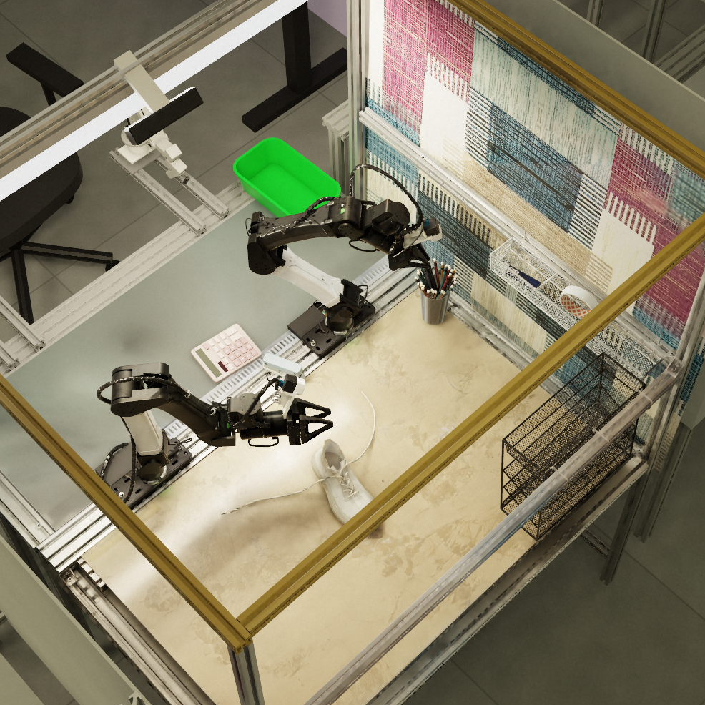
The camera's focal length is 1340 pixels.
Please report the distance between the lens and the white wire basket @ [511, 270]. (in centimeters) Digits only.
303

i need the depth for the white shoe @ [328, 460]
(in centimeters) Digits only.
319

How far is the pink calculator @ [229, 359] from me, looking through this camera? (in centimeters) Digits only.
336

